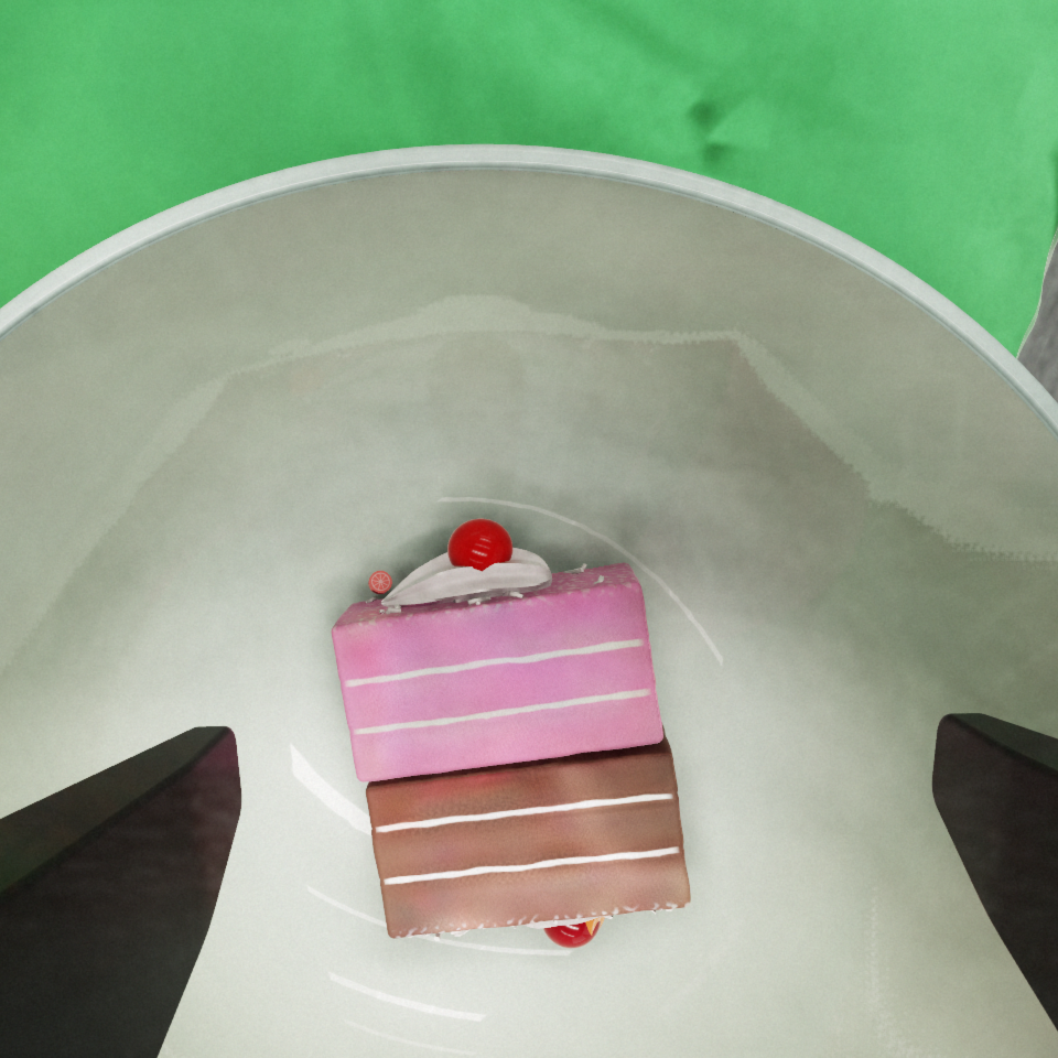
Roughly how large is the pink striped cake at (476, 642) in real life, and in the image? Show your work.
Actual size ≈ 6.2 cm
Edge pixels: (336, 662), (646, 620)
Apparent size = √((646 - 336)² + (662 - 620)²) = 313 px
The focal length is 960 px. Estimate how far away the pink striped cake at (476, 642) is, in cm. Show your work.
Depth = focal length × actual size / apparent size = 960 × 6.2 / 313 = 19.0 cm
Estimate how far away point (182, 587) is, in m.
0.20
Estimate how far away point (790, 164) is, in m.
0.21
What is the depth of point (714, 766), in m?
0.21
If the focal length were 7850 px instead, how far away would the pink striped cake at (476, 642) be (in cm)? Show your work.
Depth = focal length × actual size / apparent size = 7850 × 6.2 / 313 = 155.5 cm
